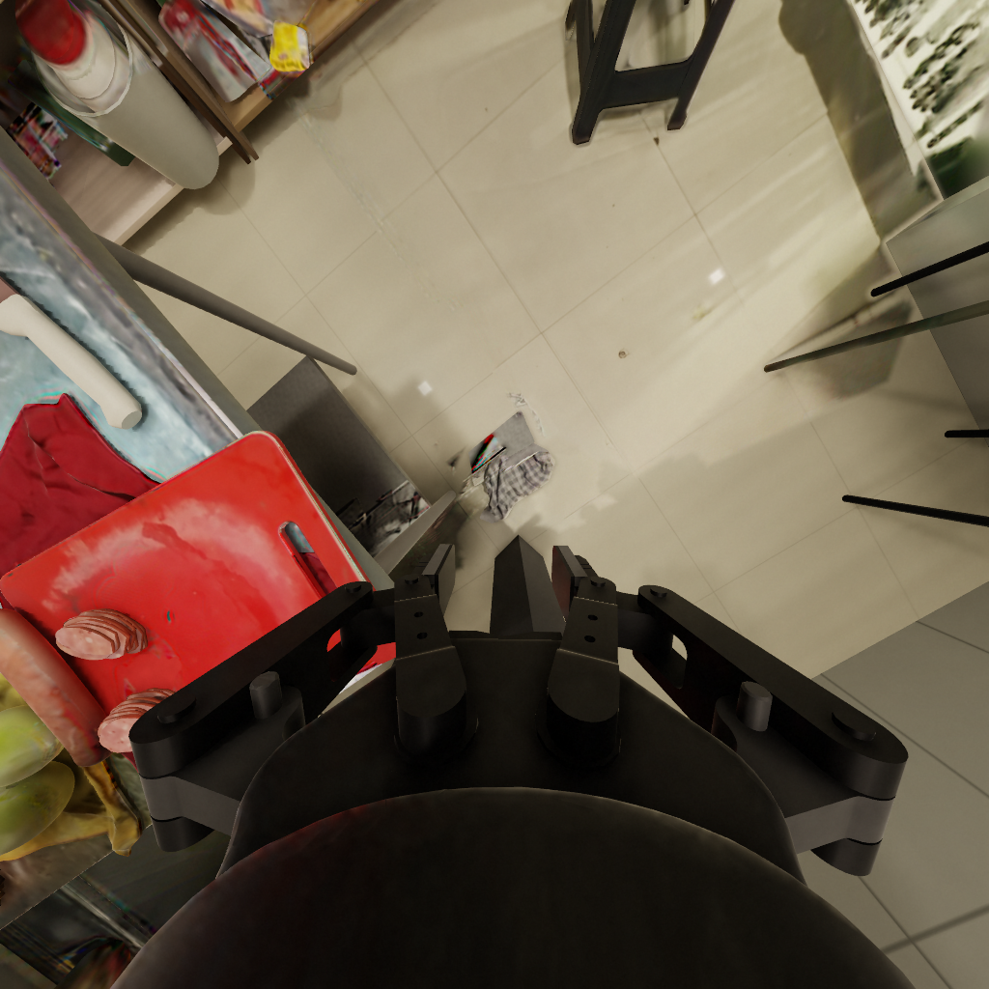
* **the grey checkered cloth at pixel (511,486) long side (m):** 0.301
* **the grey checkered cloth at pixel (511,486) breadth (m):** 0.180
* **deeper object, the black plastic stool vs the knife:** black plastic stool
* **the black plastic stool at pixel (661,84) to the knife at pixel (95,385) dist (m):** 1.466
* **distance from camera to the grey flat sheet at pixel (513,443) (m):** 1.144
